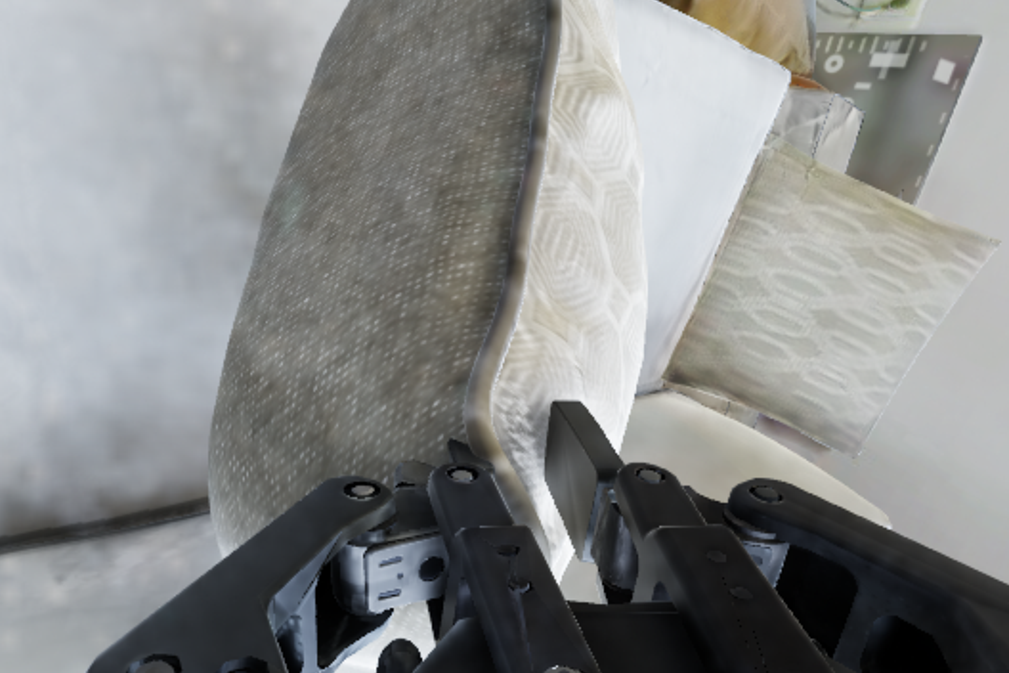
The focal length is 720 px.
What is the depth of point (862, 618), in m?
0.11
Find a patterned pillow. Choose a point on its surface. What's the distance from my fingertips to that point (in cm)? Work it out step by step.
Where the fingertips would meet: pixel (505, 435), depth ≈ 17.3 cm
Patterned pillow: pixel (826, 312), depth ≈ 126.4 cm
Forward = object depth − fingertip depth = 126.4 − 17.3 = 109.1 cm
Right of the fingertips ≈ 71.4 cm
Down from the fingertips ≈ -20.4 cm
Distance = √(forward² + right² + down²) = √(109.1² + 71.4² + (-20.4)²) = 132.0 cm
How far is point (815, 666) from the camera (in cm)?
8.0
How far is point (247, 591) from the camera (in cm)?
9.5
